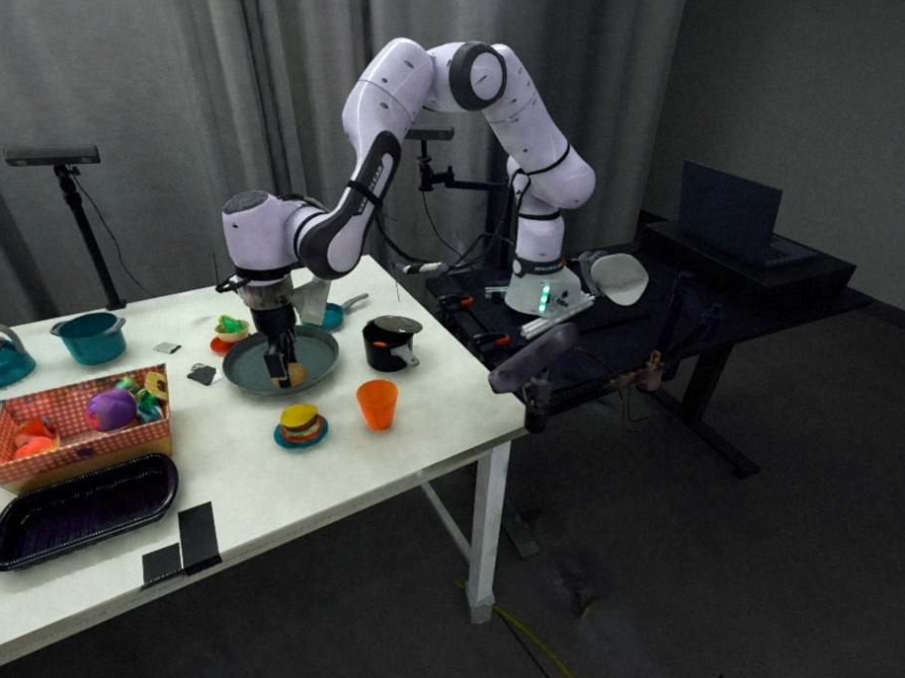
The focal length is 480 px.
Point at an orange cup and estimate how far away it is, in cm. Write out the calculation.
Location: (381, 395)
Edges: (377, 380), (377, 431)
Size in pixels = 431 - 380 = 51 px
Physical size ~ 9.9 cm
Depth = focal length * physical size / size in pixels = 480 * 9.9 / 51 = 93.2 cm
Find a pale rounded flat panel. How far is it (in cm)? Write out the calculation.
Location: (621, 272)
Edges: (601, 257), (640, 295)
Size in pixels = sqrt((640 - 601)**2 + (295 - 257)**2) = 54 px
Physical size ~ 16.2 cm
Depth = focal length * physical size / size in pixels = 480 * 16.2 / 54 = 144.0 cm
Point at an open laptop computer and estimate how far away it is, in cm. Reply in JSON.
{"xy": [737, 215], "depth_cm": 134.6}
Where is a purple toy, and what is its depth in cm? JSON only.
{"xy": [115, 408], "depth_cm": 80.7}
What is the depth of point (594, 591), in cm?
145.1
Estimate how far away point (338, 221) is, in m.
0.740
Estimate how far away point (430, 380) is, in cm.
106.1
